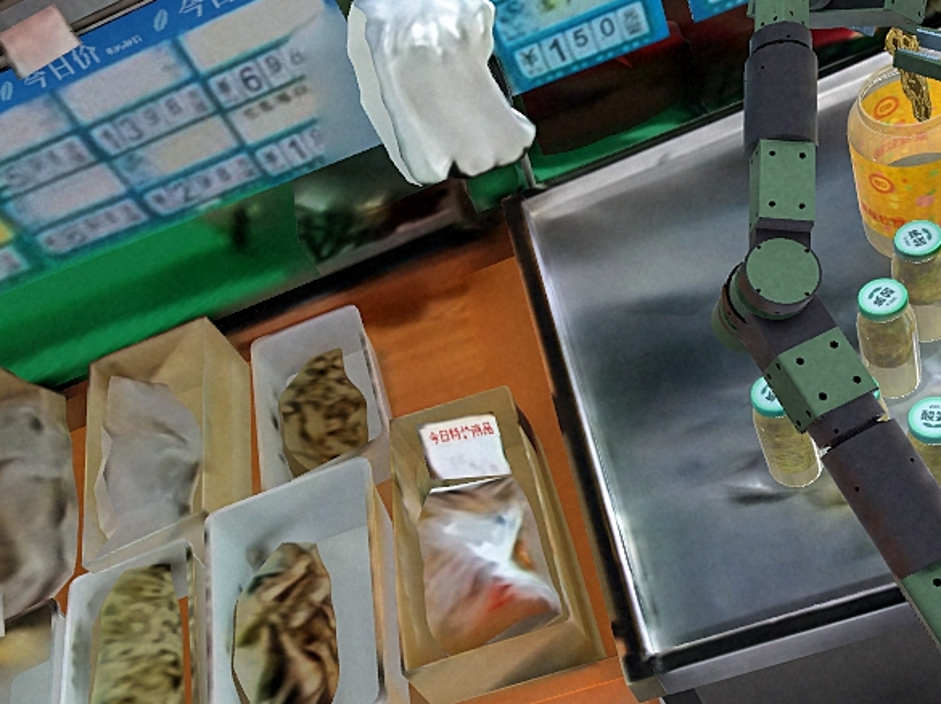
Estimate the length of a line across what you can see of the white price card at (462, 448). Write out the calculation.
Physical size ≈ 10.5 cm
Edge pixels: (423, 455), (501, 442)
Apparent size = sqrt((501 - 423)^2 + (455 - 442)^2) = 79 px
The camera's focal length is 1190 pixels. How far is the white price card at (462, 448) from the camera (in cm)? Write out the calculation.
Distance from the camera = focal length * physical size / apparent size = 1190 * 10.5 / 79 = 158.2 cm
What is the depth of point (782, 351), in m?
0.978
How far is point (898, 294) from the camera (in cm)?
130.9
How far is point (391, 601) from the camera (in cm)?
161.6
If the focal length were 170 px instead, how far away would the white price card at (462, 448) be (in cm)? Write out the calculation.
Distance from the camera = focal length * physical size / apparent size = 170 * 10.5 / 79 = 22.6 cm
